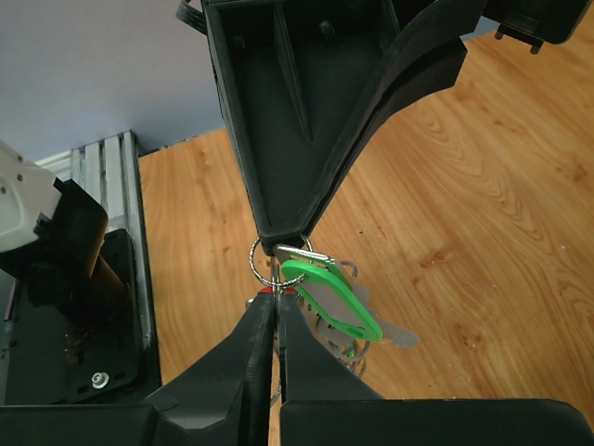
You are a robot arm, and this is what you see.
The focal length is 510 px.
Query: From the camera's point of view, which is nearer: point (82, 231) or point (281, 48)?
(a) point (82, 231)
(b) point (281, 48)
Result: (b)
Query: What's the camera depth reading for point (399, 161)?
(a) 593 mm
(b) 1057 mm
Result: (a)
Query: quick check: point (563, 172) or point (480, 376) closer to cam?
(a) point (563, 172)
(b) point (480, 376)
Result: (b)
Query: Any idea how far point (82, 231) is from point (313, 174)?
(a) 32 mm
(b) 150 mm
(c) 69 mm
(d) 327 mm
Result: (d)
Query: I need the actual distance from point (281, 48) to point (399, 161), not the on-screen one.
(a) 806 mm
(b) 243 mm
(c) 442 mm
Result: (c)
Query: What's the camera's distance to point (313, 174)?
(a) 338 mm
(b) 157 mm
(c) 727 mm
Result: (b)
